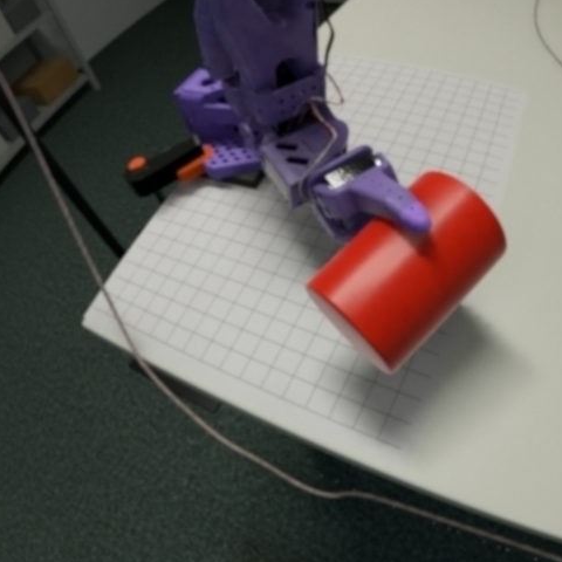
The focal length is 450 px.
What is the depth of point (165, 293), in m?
0.36
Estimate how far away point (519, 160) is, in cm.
36.7
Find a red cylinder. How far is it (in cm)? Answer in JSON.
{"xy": [377, 286], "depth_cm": 20.9}
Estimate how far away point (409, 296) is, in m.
0.21
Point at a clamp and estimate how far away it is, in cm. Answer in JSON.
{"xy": [149, 180], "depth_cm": 38.1}
